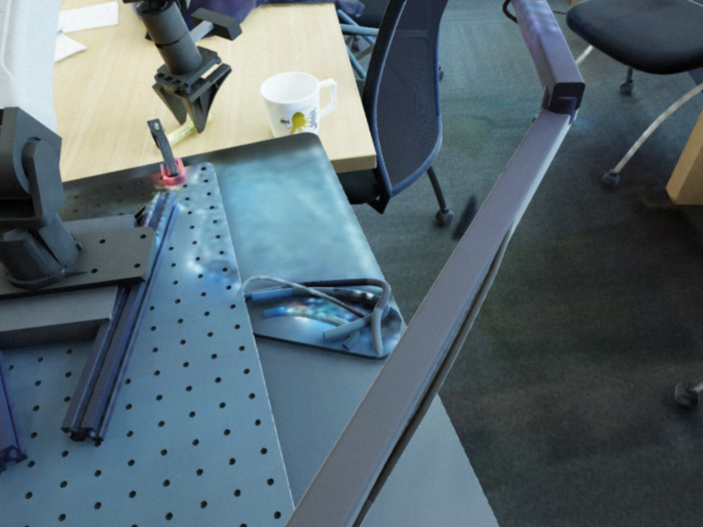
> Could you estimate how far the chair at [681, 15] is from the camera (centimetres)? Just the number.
174.9
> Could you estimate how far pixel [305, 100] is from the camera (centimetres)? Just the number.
84.6
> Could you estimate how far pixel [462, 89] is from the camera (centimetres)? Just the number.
238.3
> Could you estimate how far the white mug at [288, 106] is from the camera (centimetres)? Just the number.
84.5
